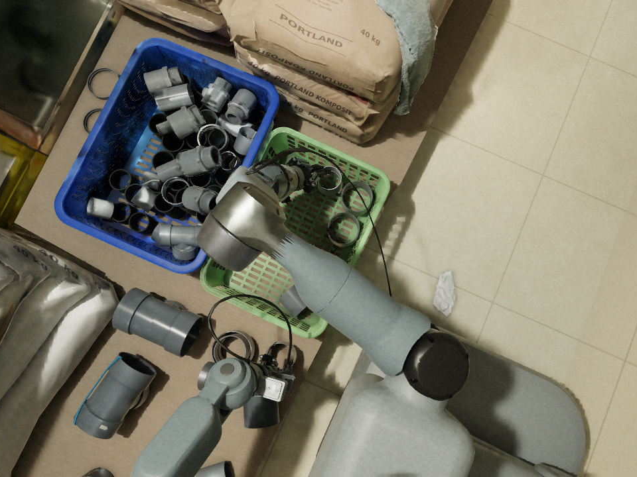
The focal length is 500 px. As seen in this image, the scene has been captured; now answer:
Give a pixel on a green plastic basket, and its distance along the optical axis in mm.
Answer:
(212,280), 1276 mm

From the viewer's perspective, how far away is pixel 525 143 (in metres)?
1.542

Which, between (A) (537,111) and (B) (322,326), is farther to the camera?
(A) (537,111)

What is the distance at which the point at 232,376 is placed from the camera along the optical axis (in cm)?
95.1

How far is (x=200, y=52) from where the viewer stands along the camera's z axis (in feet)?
4.779

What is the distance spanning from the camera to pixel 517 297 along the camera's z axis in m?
1.481

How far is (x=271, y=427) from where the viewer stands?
1.316 meters

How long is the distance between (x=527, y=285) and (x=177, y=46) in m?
1.182

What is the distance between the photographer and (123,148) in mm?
1376

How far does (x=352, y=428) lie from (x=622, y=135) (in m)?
1.377

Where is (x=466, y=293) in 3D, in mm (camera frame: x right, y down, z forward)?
(448, 166, 1489)

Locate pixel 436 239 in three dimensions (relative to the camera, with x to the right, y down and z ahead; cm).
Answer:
(36.4, 0.3, 151.3)

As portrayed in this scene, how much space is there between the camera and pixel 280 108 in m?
1.428

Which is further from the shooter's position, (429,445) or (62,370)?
(62,370)

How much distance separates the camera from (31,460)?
1.328 m

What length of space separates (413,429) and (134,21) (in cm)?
135.6

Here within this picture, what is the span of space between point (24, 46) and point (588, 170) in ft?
5.521

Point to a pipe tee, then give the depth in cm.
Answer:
(162,319), 123.6 cm

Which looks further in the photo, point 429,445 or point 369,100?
point 369,100
